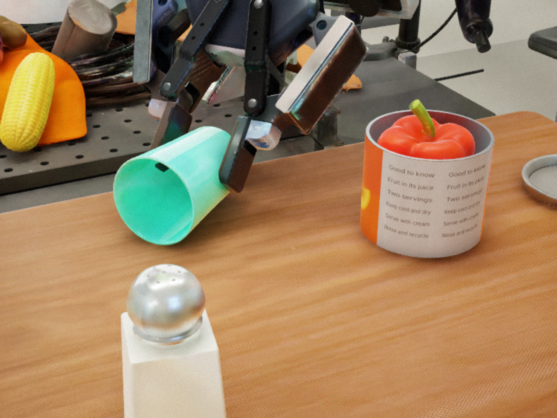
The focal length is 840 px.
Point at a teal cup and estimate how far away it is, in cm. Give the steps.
Position in the image: (191, 159)
Edge pixels: (120, 216), (218, 171)
Size in the image = sqrt((218 - 120)^2 + (216 - 171)^2) = 108 px
Real size ≈ 5.6 cm
Distance from the camera = focal length * real size / size in the image = 840 * 5.6 / 108 = 43.6 cm
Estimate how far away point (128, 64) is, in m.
0.711
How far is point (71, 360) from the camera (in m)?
0.356
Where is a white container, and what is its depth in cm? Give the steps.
Position in the image: (175, 359)
Edge pixels: (121, 343), (215, 340)
Size in the image = sqrt((215 - 121)^2 + (343 - 340)^2) = 94 px
Real size ≈ 3.1 cm
Distance from the camera = focal length * real size / size in the image = 840 * 3.1 / 94 = 27.7 cm
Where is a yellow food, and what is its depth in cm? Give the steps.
Position in the image: (25, 85)
Edge pixels: (7, 96), (49, 107)
Size in the image = sqrt((49 - 7)^2 + (107 - 96)^2) = 43 px
Real size ≈ 3.1 cm
Distance from the camera = focal length * real size / size in the image = 840 * 3.1 / 43 = 60.6 cm
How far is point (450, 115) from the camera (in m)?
0.452
